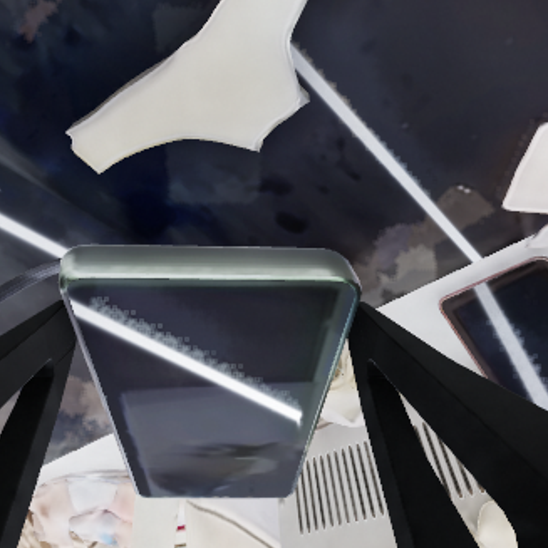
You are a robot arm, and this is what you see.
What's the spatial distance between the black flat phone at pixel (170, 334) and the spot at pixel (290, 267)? Roughly 0.039 m
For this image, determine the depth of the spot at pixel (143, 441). Roughly 0.171 m
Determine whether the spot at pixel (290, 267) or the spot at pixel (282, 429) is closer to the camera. The spot at pixel (290, 267)
